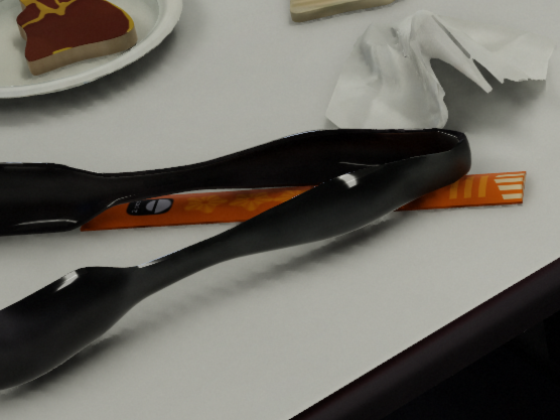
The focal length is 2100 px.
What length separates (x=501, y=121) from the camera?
3.499 feet

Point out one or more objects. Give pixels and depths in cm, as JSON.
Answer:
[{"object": "toy steak", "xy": [89, 24], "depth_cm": 121.0}, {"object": "white napkin", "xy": [404, 78], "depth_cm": 110.5}]

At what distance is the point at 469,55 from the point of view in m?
1.054

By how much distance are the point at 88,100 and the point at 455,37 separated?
225mm

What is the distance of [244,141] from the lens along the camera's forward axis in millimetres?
1099

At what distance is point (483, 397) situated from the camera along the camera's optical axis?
2.066m

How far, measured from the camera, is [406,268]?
97.8cm

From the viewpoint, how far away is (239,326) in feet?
3.167

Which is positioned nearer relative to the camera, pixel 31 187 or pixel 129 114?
pixel 31 187

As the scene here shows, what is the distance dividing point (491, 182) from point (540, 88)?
94 mm

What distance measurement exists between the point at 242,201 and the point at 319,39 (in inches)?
6.48

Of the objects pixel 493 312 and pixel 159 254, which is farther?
pixel 159 254

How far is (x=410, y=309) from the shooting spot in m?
0.951

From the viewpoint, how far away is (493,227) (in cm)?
99.1

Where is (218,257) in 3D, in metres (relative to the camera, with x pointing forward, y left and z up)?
(0.979, 0.029, -0.022)

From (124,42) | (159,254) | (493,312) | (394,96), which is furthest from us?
(124,42)

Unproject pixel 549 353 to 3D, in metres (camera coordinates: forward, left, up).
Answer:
(1.962, -0.252, -0.134)
